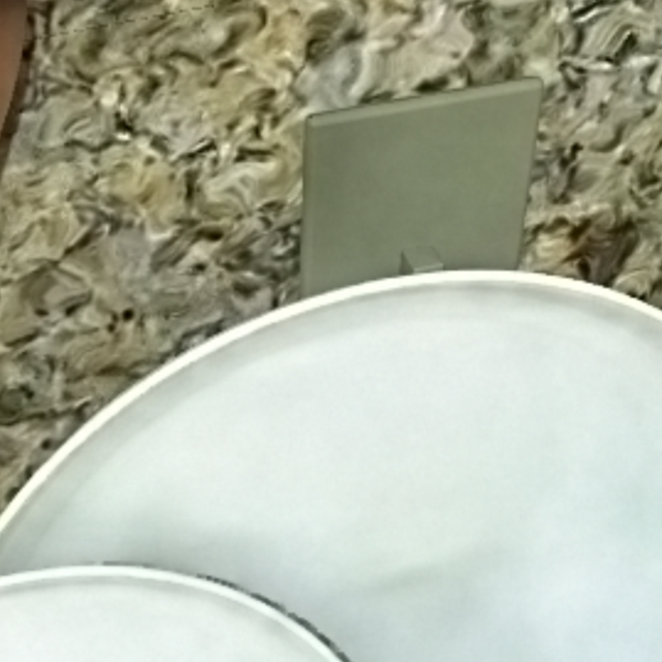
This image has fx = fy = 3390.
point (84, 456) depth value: 85.3 cm
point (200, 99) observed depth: 95.1 cm
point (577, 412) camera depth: 90.7 cm
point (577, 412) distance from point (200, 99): 14.1 cm
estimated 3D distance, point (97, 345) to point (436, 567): 13.5 cm
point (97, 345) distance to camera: 99.5 cm
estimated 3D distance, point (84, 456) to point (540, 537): 14.3 cm
